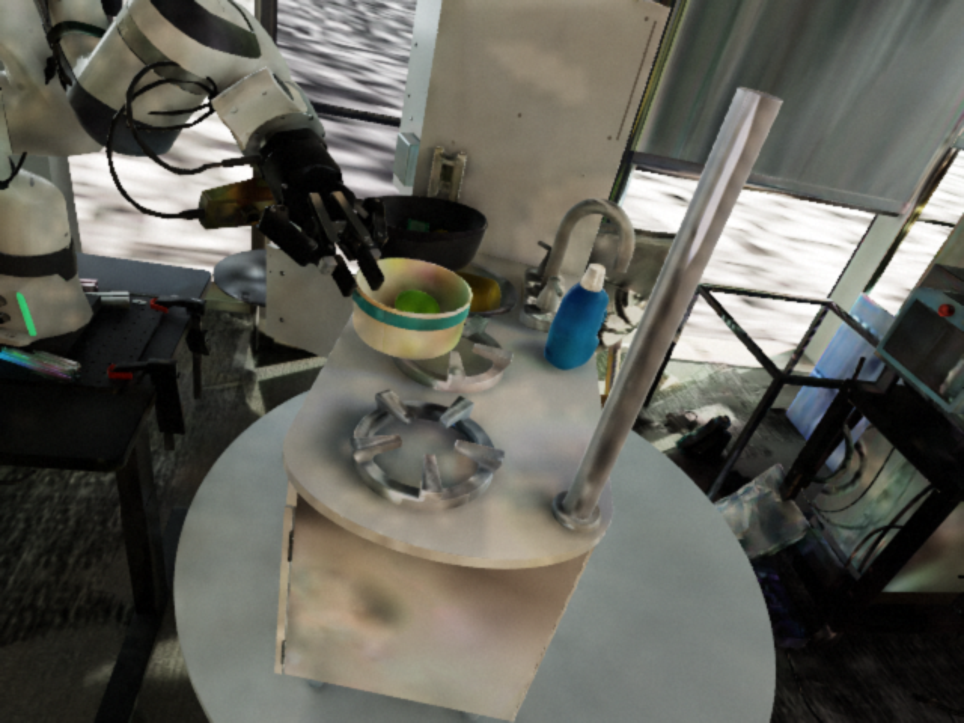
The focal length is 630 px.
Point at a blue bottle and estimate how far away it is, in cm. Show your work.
Location: (565, 354)
Opposite edges: (560, 369), (592, 290)
Size in pixels = √((592 - 560)² + (369 - 290)²) = 85 px
True size ≈ 10.1 cm
Distance from the camera = focal length × true size / size in pixels = 630 × 10.1 / 85 = 74.9 cm
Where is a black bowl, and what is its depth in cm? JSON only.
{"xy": [448, 220], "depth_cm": 91.9}
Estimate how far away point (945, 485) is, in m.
1.572
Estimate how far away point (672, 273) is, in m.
0.416
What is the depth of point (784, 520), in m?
2.094
